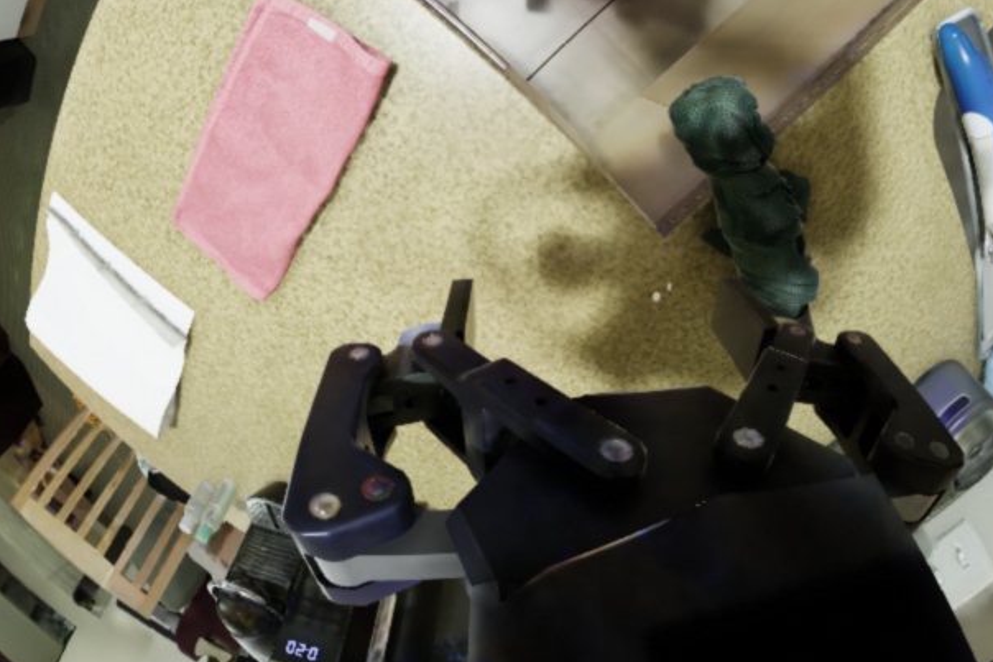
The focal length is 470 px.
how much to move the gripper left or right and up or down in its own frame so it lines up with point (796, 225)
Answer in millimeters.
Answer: right by 189 and down by 21
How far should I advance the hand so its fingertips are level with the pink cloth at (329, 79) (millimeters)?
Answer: 212
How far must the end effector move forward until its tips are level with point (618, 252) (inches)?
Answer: 8.4
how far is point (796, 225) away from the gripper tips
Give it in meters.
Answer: 0.241
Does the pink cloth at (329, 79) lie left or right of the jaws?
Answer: left
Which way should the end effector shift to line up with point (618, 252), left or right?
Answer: right
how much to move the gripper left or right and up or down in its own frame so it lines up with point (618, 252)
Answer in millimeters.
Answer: right by 60 and down by 70
